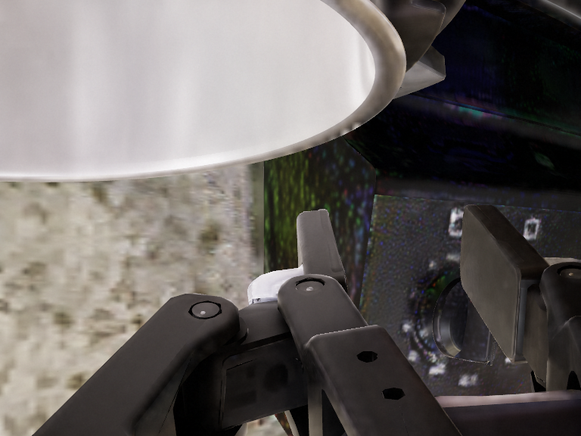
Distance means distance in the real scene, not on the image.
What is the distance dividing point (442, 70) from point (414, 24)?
0.257 ft

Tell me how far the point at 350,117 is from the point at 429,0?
0.050 m

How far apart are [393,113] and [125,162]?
0.185m

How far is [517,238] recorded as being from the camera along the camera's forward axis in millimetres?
146

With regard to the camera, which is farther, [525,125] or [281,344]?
[525,125]

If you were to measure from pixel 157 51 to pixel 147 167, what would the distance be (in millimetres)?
46

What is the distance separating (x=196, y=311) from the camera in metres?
0.119

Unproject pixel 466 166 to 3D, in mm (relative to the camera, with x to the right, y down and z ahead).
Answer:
(104, -31, 410)

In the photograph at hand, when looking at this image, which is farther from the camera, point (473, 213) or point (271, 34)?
point (271, 34)

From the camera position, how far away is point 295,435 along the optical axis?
0.408ft

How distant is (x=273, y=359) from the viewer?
0.397ft

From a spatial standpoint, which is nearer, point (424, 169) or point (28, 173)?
point (28, 173)

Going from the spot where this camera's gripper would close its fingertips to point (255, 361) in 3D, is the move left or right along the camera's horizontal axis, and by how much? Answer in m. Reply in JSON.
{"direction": "left", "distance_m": 0.032}

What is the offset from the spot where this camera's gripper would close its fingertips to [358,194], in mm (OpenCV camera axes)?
(9, -18, 178)

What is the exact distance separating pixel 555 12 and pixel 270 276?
1.361ft

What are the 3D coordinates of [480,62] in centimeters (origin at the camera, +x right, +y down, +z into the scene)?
(12.9, -10.5, 46.7)

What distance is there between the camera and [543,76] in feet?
1.701

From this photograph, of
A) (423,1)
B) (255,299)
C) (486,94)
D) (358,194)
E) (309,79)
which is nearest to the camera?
(255,299)

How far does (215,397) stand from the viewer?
120mm

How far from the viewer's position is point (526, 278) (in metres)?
0.133

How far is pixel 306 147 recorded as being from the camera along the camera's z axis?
0.780ft

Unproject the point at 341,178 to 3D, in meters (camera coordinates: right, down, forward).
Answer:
(0.027, -0.021, 0.360)

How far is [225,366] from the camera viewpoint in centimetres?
11.8

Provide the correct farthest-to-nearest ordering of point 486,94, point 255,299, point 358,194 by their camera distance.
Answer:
point 486,94 > point 358,194 > point 255,299

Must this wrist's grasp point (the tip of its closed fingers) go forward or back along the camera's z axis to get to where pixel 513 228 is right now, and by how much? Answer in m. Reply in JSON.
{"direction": "back", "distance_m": 0.021}

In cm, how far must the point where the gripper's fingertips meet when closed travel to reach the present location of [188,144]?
11.8
